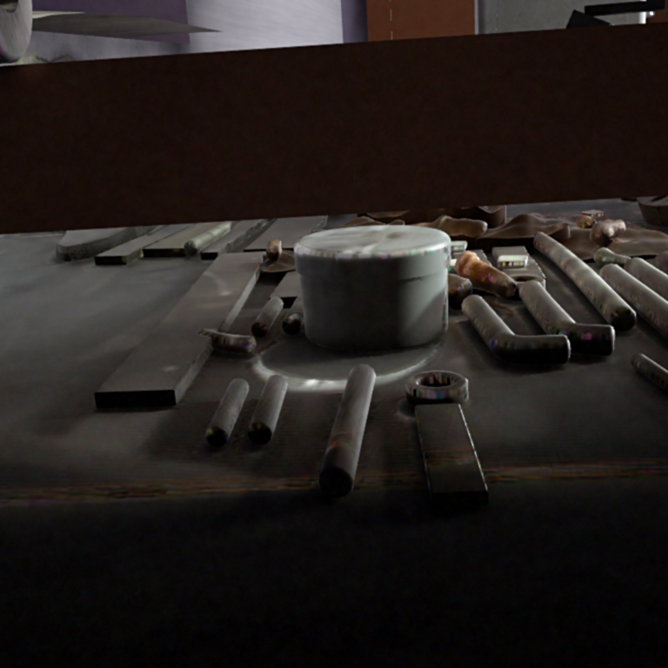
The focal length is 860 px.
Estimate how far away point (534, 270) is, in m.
0.37
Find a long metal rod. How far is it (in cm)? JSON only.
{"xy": [574, 268], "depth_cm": 35.3}
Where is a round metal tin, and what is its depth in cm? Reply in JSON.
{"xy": [342, 289], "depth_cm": 28.3}
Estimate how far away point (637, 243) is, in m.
0.41
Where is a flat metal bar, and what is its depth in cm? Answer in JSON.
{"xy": [443, 433], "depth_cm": 21.1}
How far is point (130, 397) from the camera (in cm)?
25.1
